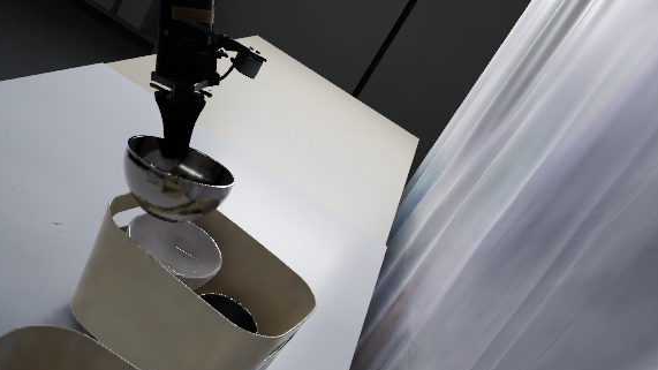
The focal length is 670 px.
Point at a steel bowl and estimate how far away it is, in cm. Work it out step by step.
Pixel: (174, 186)
Opposite edges: (123, 166), (224, 199)
Apparent size = √((224 − 123)² + (199 − 166)²) = 106 px
Physical size ≈ 10.8 cm
Distance from the camera = focal length × physical size / apparent size = 670 × 10.8 / 106 = 68.3 cm
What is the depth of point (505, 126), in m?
1.415
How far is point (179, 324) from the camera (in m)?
0.695
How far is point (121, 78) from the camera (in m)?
1.471
